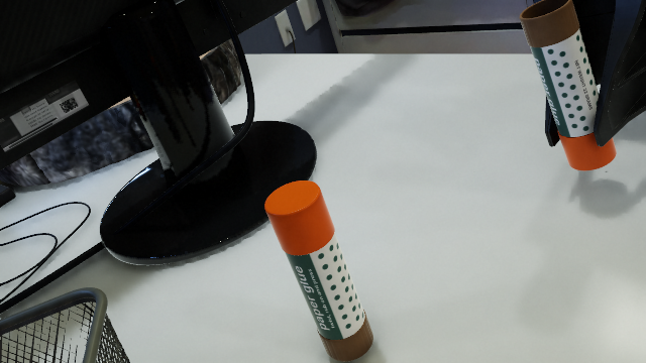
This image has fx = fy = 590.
Q1. Depth of the mesh pen holder at pixel x=59, y=307 from the viewer in inches? Reply in plain English.
A1. Relative to the camera, the mesh pen holder at pixel x=59, y=307 sits at a depth of 10.1 in.

Q2. Depth check: which is nearer the camera, point x=202, y=344 or the black cables at pixel x=242, y=65? Reply in plain English.
A2. When point x=202, y=344 and the black cables at pixel x=242, y=65 are compared by distance to the camera, the closer is point x=202, y=344.

Q3. Who is nearer to the camera, point x=413, y=26 or point x=403, y=255? Reply in plain English.
A3. Depth-wise, of point x=413, y=26 and point x=403, y=255, the nearer is point x=403, y=255.

Q4. Check whether point x=233, y=274 lies at a greater depth than point x=268, y=143. Answer yes or no.
A4. No.

Q5. Point x=73, y=336 closer than 30 in to the lens? Answer yes or no.
A5. Yes.

Q6. Please compute the straight-line distance between the mesh pen holder at pixel x=59, y=307 and the black cables at pixel x=242, y=65. (in inches) Reply in plain English.
A6. Measured in 3D, the distance from the mesh pen holder at pixel x=59, y=307 to the black cables at pixel x=242, y=65 is 11.3 in.

Q7. Roughly how far is point x=403, y=255 from point x=413, y=26 in the actual scene in inches? Reply in plain English.
A7. As the crow flies, point x=403, y=255 to point x=413, y=26 is 72.0 in.

Q8. If I drew a straight line from point x=73, y=336 to point x=233, y=274, how long would it be in inches? Reply in plain English.
A8. The real-world distance between point x=73, y=336 and point x=233, y=274 is approximately 4.8 in.

